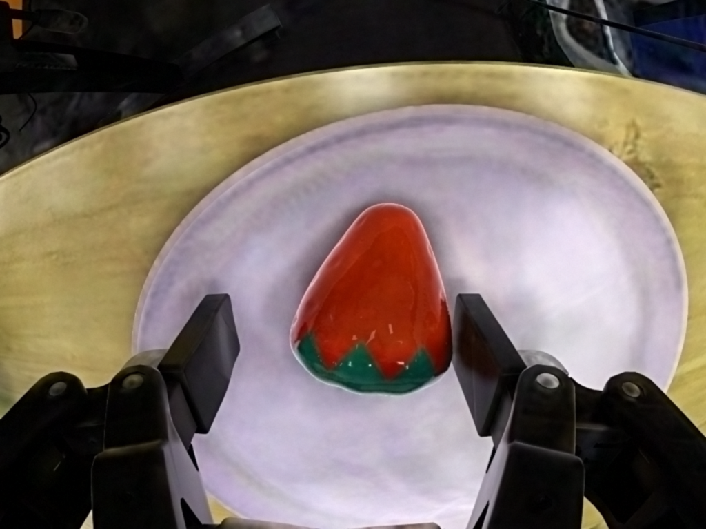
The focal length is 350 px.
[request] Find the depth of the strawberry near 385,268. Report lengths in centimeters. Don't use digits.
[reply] Eight centimetres
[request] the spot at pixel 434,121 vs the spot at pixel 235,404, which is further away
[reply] The spot at pixel 235,404
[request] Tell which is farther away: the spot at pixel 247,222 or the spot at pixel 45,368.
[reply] The spot at pixel 45,368
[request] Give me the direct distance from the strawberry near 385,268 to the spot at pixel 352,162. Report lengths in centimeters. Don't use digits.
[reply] Four centimetres
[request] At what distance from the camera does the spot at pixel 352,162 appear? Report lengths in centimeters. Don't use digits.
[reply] Ten centimetres
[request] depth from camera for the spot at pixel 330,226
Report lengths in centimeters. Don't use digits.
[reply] Eleven centimetres
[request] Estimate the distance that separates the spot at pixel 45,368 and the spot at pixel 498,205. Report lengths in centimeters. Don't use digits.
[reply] Twenty-five centimetres
